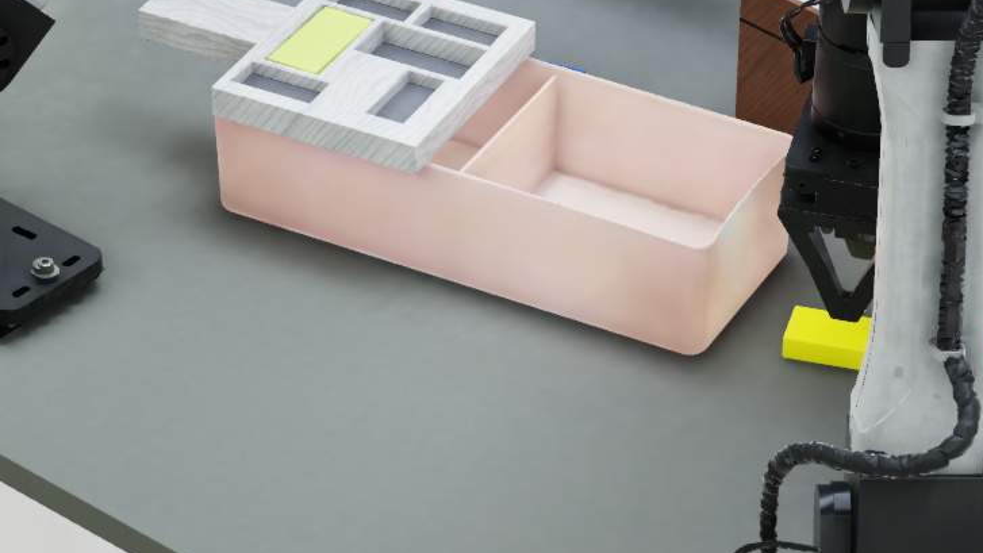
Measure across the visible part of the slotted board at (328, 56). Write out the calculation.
True span ≈ 19.1 cm
Edge pixels: (143, 6), (485, 100)
Apparent span = √((485 - 143)² + (100 - 6)²) = 355 px
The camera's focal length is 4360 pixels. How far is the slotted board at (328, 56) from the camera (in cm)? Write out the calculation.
Depth = focal length · true span / apparent span = 4360 · 19.1 / 355 = 234.6 cm
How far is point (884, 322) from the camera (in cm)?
180.4
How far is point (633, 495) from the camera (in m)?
2.07
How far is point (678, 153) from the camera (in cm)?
224.3
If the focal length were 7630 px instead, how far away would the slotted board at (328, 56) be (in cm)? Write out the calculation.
Depth = focal length · true span / apparent span = 7630 · 19.1 / 355 = 410.5 cm
